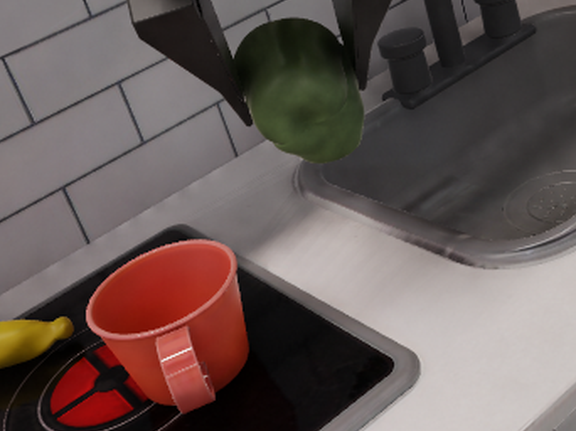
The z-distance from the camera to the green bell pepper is 317 mm.
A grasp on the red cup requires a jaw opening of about 53 mm.
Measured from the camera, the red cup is 293 mm away.
